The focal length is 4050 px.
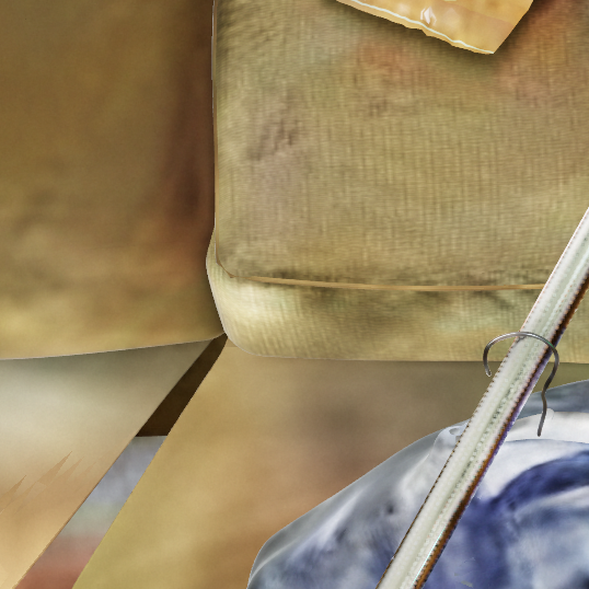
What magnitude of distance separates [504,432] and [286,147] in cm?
64.5

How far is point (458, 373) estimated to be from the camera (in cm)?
287.6

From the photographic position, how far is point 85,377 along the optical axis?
292.7cm

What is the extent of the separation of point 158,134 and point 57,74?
8.8 centimetres

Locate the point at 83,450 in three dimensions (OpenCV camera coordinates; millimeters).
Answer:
(-153, 114, 2952)

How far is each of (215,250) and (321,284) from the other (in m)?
0.08

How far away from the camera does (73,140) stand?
2.81 meters

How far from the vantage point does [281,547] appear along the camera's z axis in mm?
2405

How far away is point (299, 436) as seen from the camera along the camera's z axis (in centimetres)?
292.8

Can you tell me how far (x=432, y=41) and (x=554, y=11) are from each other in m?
0.09

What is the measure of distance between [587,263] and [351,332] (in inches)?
22.99

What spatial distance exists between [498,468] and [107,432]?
0.70m

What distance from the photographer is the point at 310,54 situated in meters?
2.82

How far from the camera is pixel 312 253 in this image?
2.75 m

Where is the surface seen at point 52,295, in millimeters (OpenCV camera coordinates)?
(-168, 0, 2804)

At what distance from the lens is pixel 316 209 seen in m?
2.76

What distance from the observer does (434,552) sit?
2138 mm

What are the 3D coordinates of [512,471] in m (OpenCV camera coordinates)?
(0.123, 0.100, 2.285)
